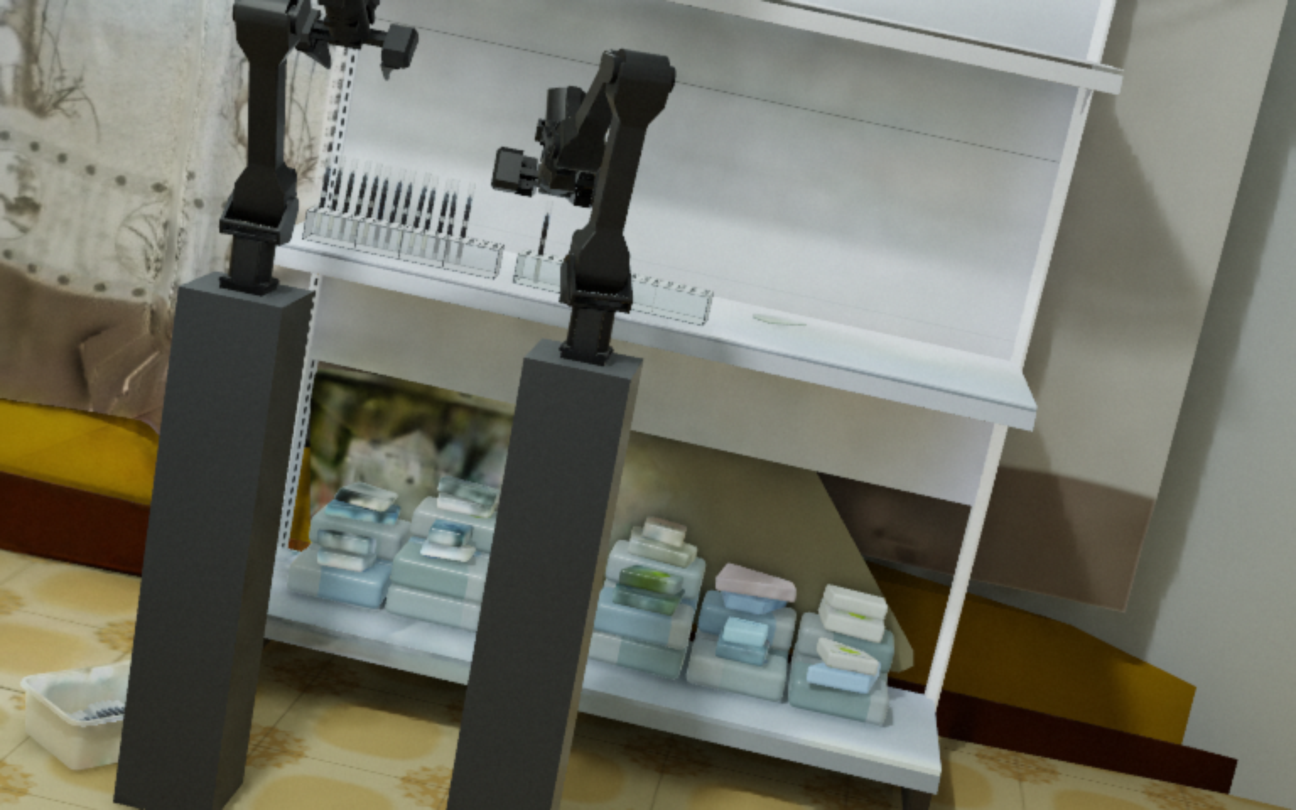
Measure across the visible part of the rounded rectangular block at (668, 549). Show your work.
True size ≈ 11.4 cm
Edges: (629, 539), (695, 556)
Size in the image = √((695 − 629)² + (556 − 539)²) = 68 px
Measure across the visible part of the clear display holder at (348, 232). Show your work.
True size ≈ 30.6 cm
Edges: (305, 221), (500, 262)
Size in the image = √((500 − 305)² + (262 − 221)²) = 199 px
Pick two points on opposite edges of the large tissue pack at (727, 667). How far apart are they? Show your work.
True size ≈ 15.9 cm
Edges: (690, 659), (786, 681)
Size in the image = √((786 − 690)² + (681 − 659)²) = 98 px
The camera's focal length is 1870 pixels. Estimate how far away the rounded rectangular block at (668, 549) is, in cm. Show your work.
Depth = focal length × true size / size in the image = 1870 × 11.4 / 68 = 313.5 cm
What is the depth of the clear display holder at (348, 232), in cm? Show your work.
Depth = focal length × true size / size in the image = 1870 × 30.6 / 199 = 287.5 cm
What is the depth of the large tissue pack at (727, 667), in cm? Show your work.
Depth = focal length × true size / size in the image = 1870 × 15.9 / 98 = 303.4 cm
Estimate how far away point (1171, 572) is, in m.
3.311
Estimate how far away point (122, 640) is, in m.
3.139
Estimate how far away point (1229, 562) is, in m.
3.291
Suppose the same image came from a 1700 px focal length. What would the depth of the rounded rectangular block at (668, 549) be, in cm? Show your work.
Depth = focal length × true size / size in the image = 1700 × 11.4 / 68 = 285.0 cm
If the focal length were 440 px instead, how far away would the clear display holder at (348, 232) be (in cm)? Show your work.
Depth = focal length × true size / size in the image = 440 × 30.6 / 199 = 67.7 cm
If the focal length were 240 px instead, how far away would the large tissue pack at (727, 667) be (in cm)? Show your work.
Depth = focal length × true size / size in the image = 240 × 15.9 / 98 = 38.9 cm
